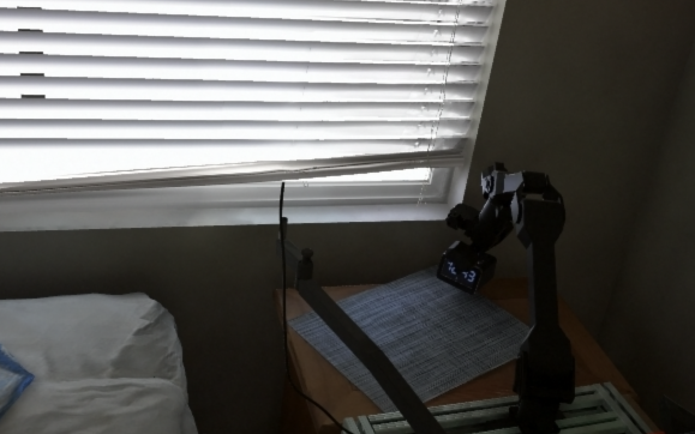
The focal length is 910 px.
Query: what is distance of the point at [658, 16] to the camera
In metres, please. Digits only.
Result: 1.95
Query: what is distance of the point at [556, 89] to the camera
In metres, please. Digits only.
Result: 1.98
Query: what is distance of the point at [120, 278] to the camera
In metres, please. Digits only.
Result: 1.95
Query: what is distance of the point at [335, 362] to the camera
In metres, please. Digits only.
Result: 1.77
